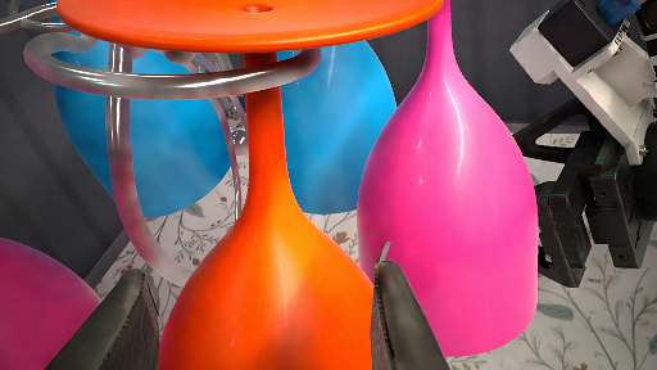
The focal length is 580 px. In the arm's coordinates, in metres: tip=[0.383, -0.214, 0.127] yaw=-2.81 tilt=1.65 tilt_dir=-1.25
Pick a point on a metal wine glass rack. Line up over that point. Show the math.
Metal wine glass rack: pixel (58, 73)
Going straight down, the gripper lands: below the picture
Error right in the picture ≈ -0.024 m
Error up in the picture ≈ 0.014 m
Picture right, in the arm's axes = (cos(yaw), sin(yaw)) = (cos(-2.81), sin(-2.81)) = (-0.946, -0.326)
Picture up, in the arm's axes = (-sin(yaw), cos(yaw)) = (0.326, -0.946)
Move = error right * picture right + error up * picture up = -0.024 * (-0.946, -0.326) + 0.014 * (0.326, -0.946) = (0.027, -0.005) m
New position = tip + move = (0.383, -0.214) + (0.027, -0.005) = (0.410, -0.219) m
Length of the move = sqrt(0.027^2 + (-0.005)^2) = 0.027 m
Already lined up (within 0.02 m)? 0.027 >= 0.02, so no
